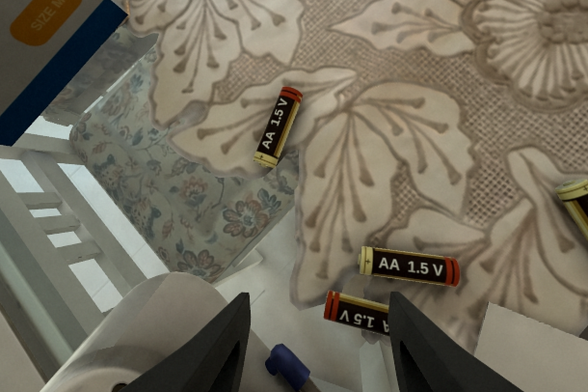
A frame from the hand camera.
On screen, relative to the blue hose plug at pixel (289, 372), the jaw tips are higher.
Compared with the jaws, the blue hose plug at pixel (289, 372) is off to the left.
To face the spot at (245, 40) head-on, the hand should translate 2.0 inches to the left and 3.9 inches up.
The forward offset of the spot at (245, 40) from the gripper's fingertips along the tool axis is 5.0 inches.
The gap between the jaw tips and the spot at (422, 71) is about 5.7 inches.
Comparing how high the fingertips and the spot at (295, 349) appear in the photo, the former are higher.
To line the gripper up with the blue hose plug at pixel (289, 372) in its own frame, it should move 0.5 inches to the left and 2.4 inches down.
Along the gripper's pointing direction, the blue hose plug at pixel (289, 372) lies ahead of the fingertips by 0.8 inches.
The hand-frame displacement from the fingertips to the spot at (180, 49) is 3.8 inches to the left, 3.7 inches up and 5.1 inches forward.
